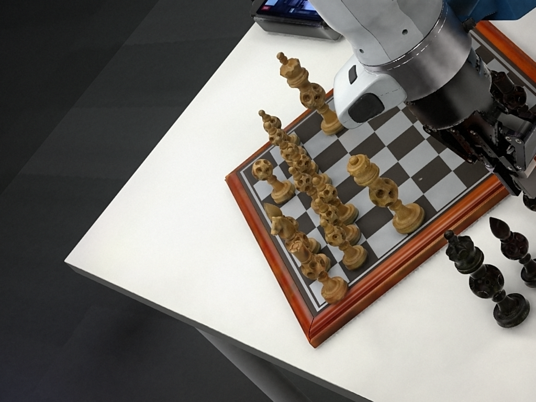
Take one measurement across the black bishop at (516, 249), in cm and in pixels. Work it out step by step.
Actual size ≈ 2.5 cm
Endpoints: (504, 256), (528, 244)
Size in pixels = √((528 − 504)² + (256 − 244)²) = 27 px
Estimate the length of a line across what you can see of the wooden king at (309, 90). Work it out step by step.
Actual size ≈ 2.8 cm
Endpoints: (299, 99), (319, 84)
Size in pixels = √((319 − 299)² + (99 − 84)²) = 25 px
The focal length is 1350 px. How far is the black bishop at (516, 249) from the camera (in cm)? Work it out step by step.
Distance from the camera = focal length × actual size ÷ size in pixels = 1350 × 2.5 ÷ 27 = 125.0 cm
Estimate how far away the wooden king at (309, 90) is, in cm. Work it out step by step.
Distance from the camera = focal length × actual size ÷ size in pixels = 1350 × 2.8 ÷ 25 = 151.2 cm
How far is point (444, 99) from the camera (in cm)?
114.2
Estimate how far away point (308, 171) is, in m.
1.532
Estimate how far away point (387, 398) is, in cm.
129.1
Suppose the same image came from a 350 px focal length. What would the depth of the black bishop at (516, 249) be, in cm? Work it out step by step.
Distance from the camera = focal length × actual size ÷ size in pixels = 350 × 2.5 ÷ 27 = 32.4 cm
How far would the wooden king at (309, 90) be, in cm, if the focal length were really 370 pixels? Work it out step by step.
Distance from the camera = focal length × actual size ÷ size in pixels = 370 × 2.8 ÷ 25 = 41.4 cm
